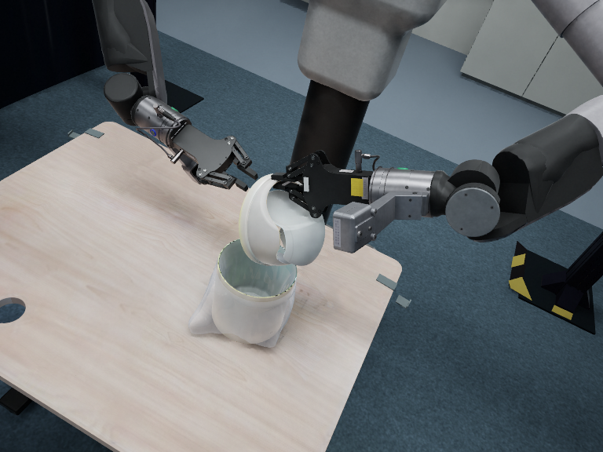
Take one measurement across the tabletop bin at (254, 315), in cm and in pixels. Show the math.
Actual span: about 14.4 cm
Opposite edges: (208, 282), (288, 319)
Span in the image = sqrt((288 - 208)^2 + (319 - 282)^2) = 88 px
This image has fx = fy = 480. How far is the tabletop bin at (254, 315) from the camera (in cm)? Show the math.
Distance from the camera = focal length * actual span / span in the image = 480 * 14.4 / 88 = 78.5 cm
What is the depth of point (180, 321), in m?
0.82
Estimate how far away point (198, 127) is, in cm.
224.8
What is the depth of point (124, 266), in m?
0.88
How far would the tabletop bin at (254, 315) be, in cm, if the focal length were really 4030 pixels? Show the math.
Distance from the camera = focal length * actual span / span in the image = 4030 * 14.4 / 88 = 659.5 cm
